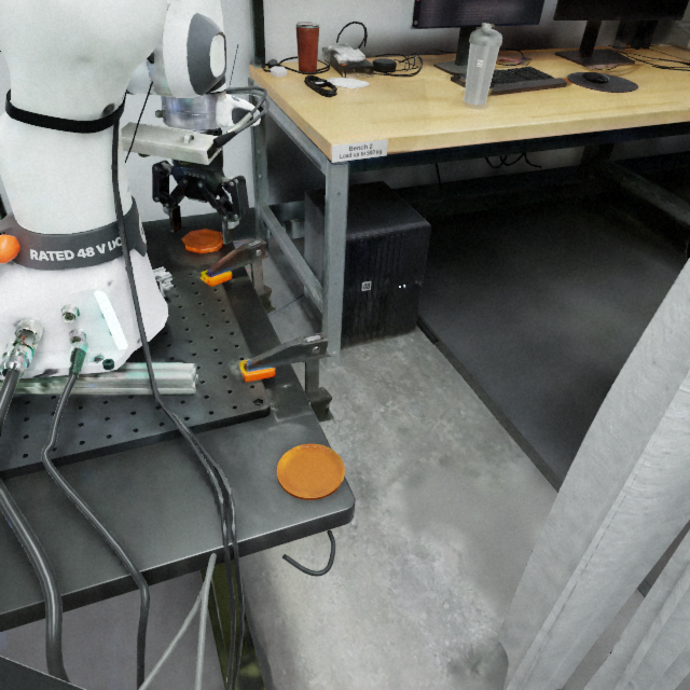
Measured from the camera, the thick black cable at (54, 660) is 0.43 metres away.
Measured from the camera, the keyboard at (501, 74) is 2.12 metres away.
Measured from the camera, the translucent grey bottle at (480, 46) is 1.76 metres away.
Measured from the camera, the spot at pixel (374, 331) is 2.07 metres away.
